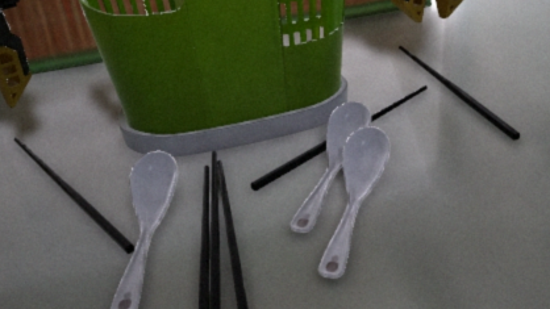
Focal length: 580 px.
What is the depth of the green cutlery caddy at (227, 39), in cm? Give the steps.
Actual span ≈ 23.0 cm
Endpoints: (104, 64), (344, 17)
Span in the image = √((344 - 104)² + (64 - 17)²) = 245 px
Depth = focal length × actual span / span in the image = 580 × 23.0 / 245 = 54.4 cm
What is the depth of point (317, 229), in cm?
43.9
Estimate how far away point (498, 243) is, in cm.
41.4
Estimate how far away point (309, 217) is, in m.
0.44
